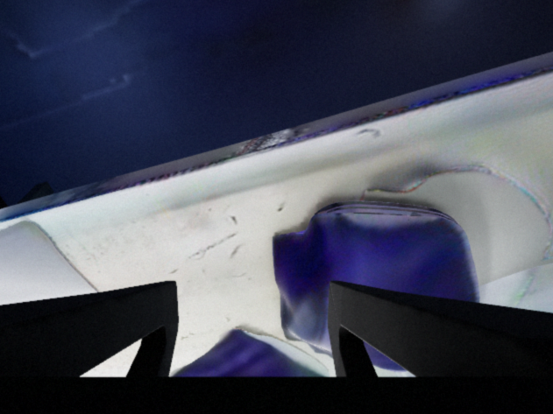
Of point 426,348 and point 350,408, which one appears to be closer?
point 350,408

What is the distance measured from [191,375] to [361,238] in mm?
313

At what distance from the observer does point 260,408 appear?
2.7cm

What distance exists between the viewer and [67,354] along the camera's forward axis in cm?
5.0

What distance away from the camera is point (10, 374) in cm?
3.9

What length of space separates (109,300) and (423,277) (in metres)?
0.356

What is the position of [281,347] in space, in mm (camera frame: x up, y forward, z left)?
(-175, 483, -6)

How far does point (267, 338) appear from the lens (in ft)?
1.549

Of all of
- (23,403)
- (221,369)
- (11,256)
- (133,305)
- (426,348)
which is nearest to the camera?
(23,403)

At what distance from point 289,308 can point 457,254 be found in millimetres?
171

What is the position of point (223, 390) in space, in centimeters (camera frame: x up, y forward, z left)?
(-1.3, 2.8, 0.4)

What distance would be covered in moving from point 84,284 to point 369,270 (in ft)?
0.990

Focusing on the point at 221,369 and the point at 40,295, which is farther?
the point at 221,369

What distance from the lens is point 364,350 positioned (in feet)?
0.309

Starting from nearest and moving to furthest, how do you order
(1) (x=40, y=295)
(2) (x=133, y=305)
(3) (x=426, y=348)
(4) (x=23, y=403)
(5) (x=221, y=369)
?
(4) (x=23, y=403)
(3) (x=426, y=348)
(2) (x=133, y=305)
(1) (x=40, y=295)
(5) (x=221, y=369)

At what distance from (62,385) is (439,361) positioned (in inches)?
1.63

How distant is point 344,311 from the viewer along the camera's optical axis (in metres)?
0.090

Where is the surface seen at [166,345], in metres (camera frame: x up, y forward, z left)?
(-0.034, 0.094, 0.027)

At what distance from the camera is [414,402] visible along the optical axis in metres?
0.028

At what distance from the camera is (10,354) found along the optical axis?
0.039 m

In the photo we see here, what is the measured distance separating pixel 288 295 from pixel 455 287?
16.5 cm

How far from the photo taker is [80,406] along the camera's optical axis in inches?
1.04

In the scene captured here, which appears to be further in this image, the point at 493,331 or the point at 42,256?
the point at 42,256
